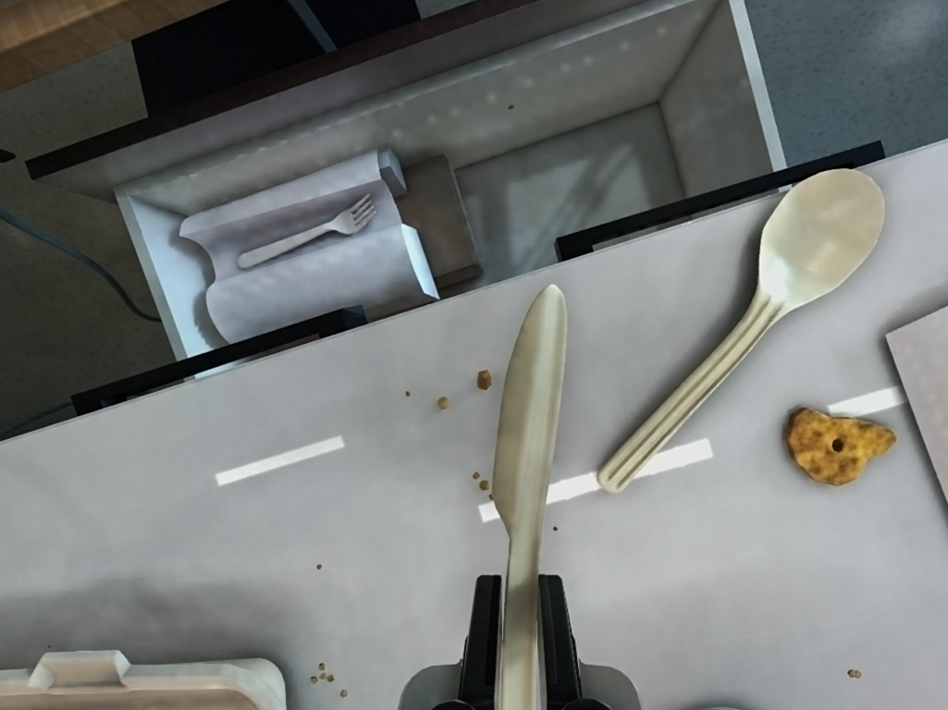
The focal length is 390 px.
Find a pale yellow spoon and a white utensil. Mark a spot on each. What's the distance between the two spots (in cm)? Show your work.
Pale yellow spoon: at (803, 227), depth ≈ 14.7 cm
White utensil: at (346, 227), depth ≈ 45.6 cm
Gap across the image ≈ 31.7 cm
Depth gap = 45.6 - 14.7 = 30.9 cm
Distance = √(gap across the image² + depth gap²) = √(31.7² + 30.9²) = 44.3 cm
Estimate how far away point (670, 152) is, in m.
0.571
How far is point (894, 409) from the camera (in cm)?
15.3
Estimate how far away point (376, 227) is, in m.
0.457
